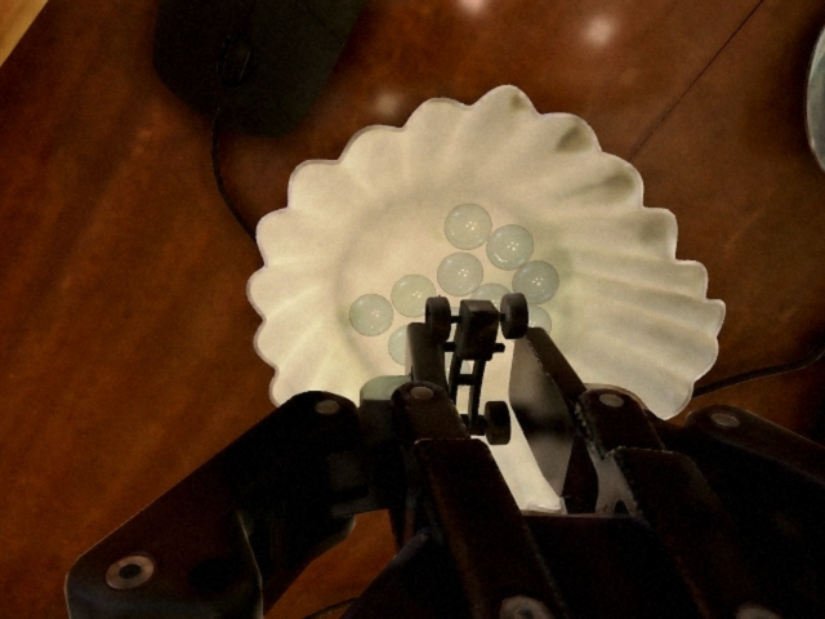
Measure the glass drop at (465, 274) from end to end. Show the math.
True size ≈ 1.7 cm
Edges: (437, 274), (483, 274)
Size in the image = 483 - 437 = 46 px
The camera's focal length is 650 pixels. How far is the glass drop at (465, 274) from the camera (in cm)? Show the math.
Depth = focal length · true size / size in the image = 650 · 1.7 / 46 = 24.0 cm
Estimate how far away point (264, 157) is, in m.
0.244
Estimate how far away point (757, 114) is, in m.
0.233
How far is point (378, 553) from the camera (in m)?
0.315
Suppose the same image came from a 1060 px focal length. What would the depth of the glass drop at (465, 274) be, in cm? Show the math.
Depth = focal length · true size / size in the image = 1060 · 1.7 / 46 = 39.2 cm
